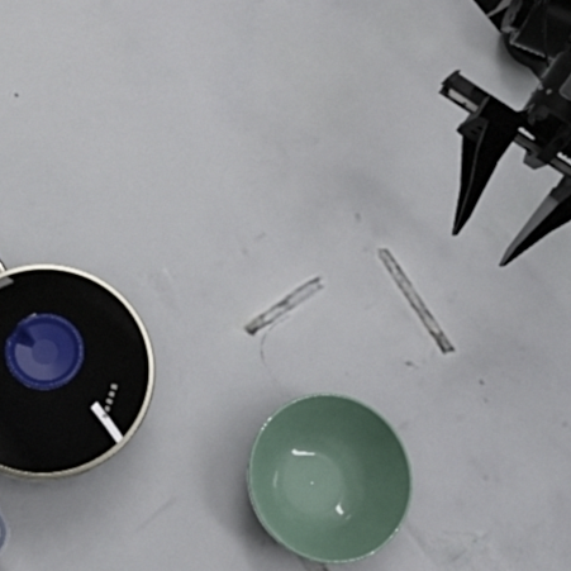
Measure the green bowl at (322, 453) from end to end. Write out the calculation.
Actual span ≈ 12.9 cm
Edge pixels: (254, 440), (406, 516)
Span in pixels = sqrt((406 - 254)^2 + (516 - 440)^2) = 170 px
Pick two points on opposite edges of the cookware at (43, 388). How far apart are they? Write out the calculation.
Actual span ≈ 16.2 cm
Edge pixels: (43, 264), (43, 480)
Span in pixels = 480 - 264 = 216 px
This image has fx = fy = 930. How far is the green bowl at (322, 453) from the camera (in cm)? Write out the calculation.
Distance = focal length * actual span / span in pixels = 930 * 12.9 / 170 = 70.6 cm
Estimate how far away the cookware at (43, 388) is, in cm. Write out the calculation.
Distance = focal length * actual span / span in pixels = 930 * 16.2 / 216 = 69.8 cm
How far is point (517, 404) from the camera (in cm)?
81.7
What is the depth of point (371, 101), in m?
0.887
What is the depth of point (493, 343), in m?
0.831
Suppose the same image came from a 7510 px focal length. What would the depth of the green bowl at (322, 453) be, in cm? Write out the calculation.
Distance = focal length * actual span / span in pixels = 7510 * 12.9 / 170 = 569.9 cm
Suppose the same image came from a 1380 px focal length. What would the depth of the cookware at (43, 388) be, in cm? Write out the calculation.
Distance = focal length * actual span / span in pixels = 1380 * 16.2 / 216 = 103.5 cm
